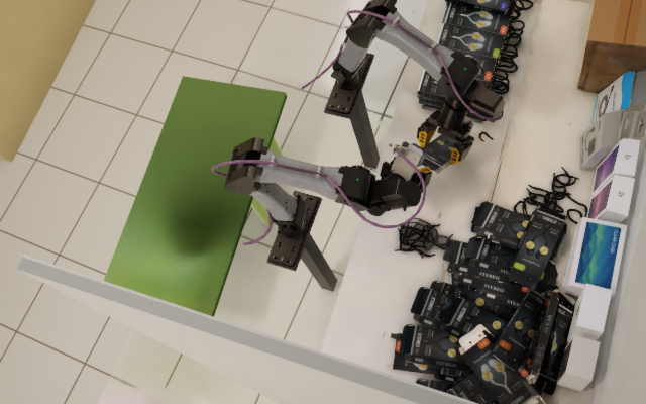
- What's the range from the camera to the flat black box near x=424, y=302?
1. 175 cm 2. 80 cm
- 1
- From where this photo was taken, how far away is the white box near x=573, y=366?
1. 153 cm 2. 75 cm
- 1
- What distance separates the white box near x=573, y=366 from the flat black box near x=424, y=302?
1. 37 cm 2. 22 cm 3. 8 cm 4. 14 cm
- 1
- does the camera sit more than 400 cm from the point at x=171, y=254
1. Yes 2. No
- 2
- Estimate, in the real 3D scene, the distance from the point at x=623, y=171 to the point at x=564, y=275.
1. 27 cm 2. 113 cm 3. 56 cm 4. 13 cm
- 1
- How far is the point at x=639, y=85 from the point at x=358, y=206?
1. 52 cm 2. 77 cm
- 2
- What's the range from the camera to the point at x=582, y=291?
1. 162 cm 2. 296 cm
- 1
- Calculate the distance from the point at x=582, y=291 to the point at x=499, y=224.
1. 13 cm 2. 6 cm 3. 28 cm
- 3
